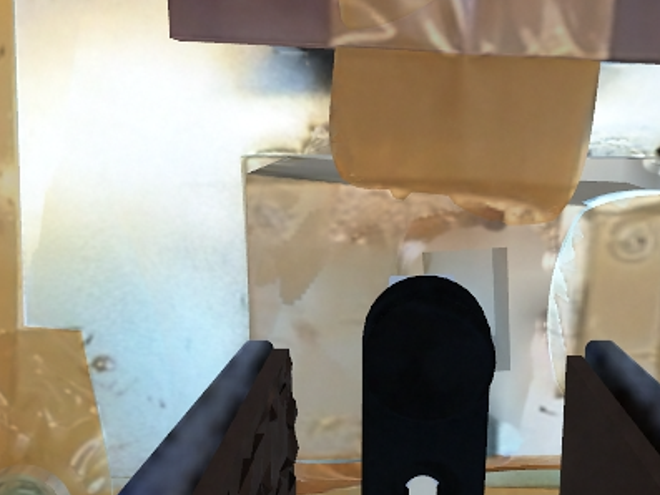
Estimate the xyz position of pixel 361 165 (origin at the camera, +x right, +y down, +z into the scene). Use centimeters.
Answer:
(0.7, -1.7, 11.7)

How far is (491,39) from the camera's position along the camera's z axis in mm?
96

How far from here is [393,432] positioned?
4.20 inches

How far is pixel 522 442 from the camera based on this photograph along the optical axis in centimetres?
12.9

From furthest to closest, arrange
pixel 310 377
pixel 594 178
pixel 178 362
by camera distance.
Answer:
pixel 178 362 > pixel 594 178 > pixel 310 377

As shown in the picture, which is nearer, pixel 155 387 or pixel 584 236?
pixel 584 236

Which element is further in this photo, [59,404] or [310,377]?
[59,404]

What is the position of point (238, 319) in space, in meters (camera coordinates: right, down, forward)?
(-0.029, 0.023, 0.197)

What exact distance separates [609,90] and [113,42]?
0.149 meters

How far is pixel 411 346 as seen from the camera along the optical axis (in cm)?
9.4

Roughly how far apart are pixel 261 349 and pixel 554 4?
0.073 meters

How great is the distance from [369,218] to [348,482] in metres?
0.077

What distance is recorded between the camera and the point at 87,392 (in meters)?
0.208

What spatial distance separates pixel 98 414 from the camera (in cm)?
21.0

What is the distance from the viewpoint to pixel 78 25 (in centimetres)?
18.1

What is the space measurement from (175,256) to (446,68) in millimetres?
121

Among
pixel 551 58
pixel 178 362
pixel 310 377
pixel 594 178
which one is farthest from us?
pixel 178 362

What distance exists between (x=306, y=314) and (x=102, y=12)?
116 millimetres

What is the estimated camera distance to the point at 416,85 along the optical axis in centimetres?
10.3

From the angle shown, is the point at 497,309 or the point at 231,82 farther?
the point at 231,82

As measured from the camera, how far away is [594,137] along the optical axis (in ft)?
0.556

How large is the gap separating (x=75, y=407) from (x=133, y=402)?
0.063 ft

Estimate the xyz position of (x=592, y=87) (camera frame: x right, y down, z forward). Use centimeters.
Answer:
(4.8, -2.9, 10.0)
